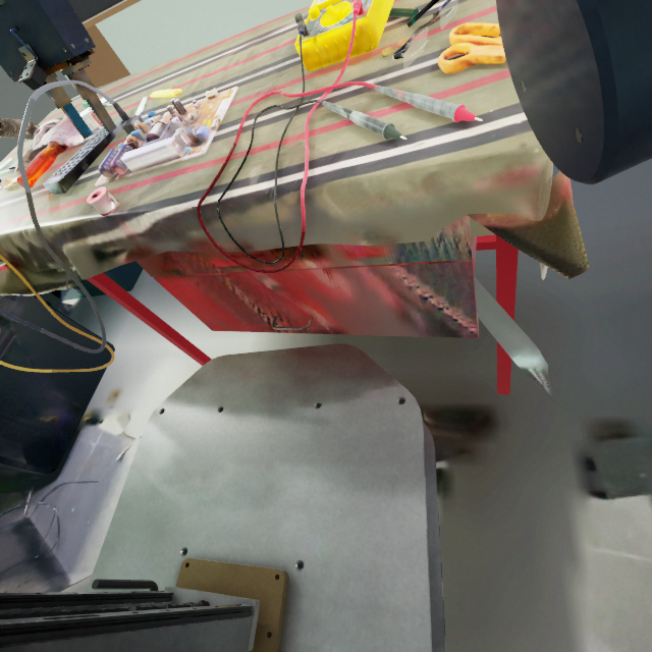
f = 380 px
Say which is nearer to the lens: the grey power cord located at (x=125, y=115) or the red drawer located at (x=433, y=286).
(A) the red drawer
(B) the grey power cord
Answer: (A) the red drawer
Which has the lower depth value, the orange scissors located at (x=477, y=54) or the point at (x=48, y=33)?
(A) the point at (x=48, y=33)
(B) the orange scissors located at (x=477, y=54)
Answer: (B) the orange scissors located at (x=477, y=54)
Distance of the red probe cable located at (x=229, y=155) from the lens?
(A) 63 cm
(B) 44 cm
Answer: (B) 44 cm
